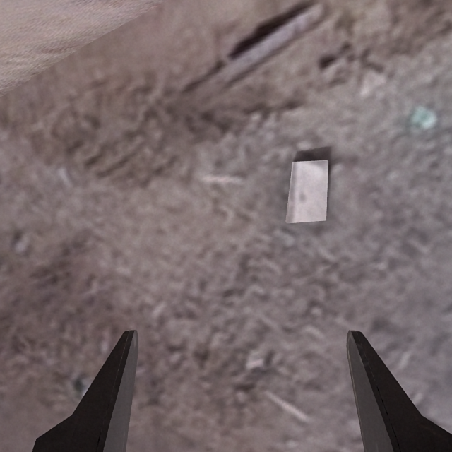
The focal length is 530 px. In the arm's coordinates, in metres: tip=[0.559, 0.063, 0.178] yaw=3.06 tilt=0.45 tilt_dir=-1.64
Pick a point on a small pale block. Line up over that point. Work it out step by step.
Small pale block: pixel (299, 207)
Going straight down, the gripper lands at: (237, 246)
Gap right in the picture ≈ 0.026 m
Gap up in the picture ≈ 0.018 m
Picture right, in the arm's axes = (cos(yaw), sin(yaw)) = (cos(3.06), sin(3.06)) = (-0.997, 0.082)
Picture up, in the arm's axes = (-sin(yaw), cos(yaw)) = (-0.082, -0.997)
Move = gap right × picture right + gap up × picture up = 0.026 × (-0.997, 0.082) + 0.018 × (-0.082, -0.997) = (-0.027, -0.016) m
New position = tip + move = (0.559, 0.063) + (-0.027, -0.016) = (0.532, 0.047) m
Length of the move = √((-0.027)² + (-0.016)²) = 0.031 m
Lined up to begin with (within 0.02 m)? 0.031 ≥ 0.02, so no
